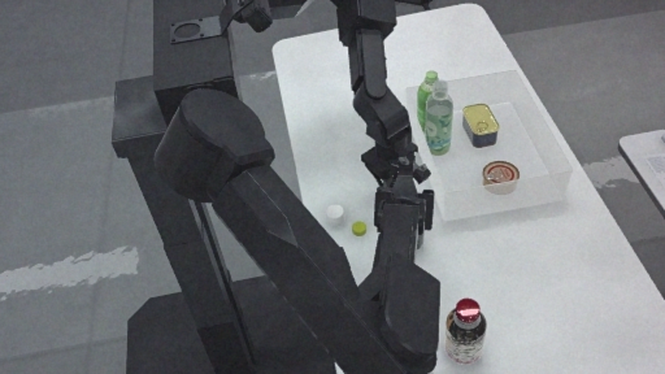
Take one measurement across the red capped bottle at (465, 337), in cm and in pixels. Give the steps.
Actual size ≈ 6.3 cm
Edge pixels: (445, 334), (484, 340)
Size in the image = √((484 − 445)² + (340 − 334)²) = 39 px
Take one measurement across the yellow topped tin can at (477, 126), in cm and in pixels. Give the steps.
Actual size ≈ 7.1 cm
Edge pixels: (466, 132), (495, 118)
Size in the image = √((495 − 466)² + (132 − 118)²) = 32 px
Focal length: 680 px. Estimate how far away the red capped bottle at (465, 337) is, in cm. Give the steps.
Distance from the camera = focal length × actual size ÷ size in the image = 680 × 6.3 ÷ 39 = 109.8 cm
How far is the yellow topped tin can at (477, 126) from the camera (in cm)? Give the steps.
Distance from the camera = focal length × actual size ÷ size in the image = 680 × 7.1 ÷ 32 = 150.9 cm
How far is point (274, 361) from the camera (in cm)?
178.3
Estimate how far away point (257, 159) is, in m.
0.888
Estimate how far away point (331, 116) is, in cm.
163.7
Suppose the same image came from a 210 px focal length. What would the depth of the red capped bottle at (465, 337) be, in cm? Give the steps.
Distance from the camera = focal length × actual size ÷ size in the image = 210 × 6.3 ÷ 39 = 33.9 cm
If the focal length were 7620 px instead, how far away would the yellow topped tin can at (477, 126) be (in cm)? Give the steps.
Distance from the camera = focal length × actual size ÷ size in the image = 7620 × 7.1 ÷ 32 = 1690.7 cm
